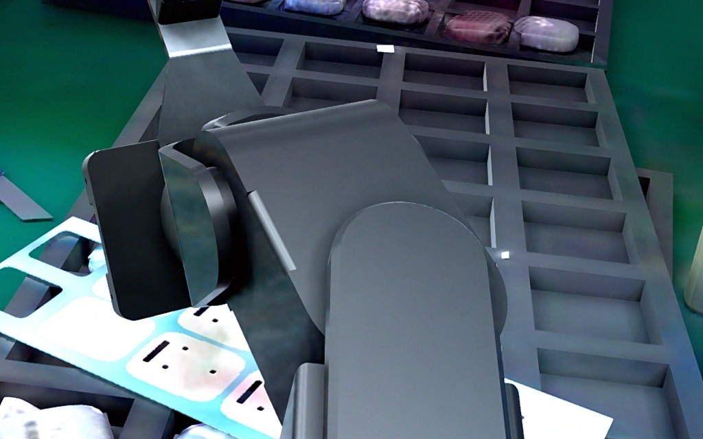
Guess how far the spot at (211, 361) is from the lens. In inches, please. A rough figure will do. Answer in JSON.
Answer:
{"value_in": 18}
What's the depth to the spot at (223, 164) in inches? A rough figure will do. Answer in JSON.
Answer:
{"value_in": 12}
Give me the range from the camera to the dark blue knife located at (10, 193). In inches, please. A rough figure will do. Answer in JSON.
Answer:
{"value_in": 25}
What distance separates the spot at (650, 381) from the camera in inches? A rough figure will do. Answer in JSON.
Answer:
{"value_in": 19}
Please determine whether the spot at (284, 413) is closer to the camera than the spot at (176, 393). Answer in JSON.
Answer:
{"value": true}
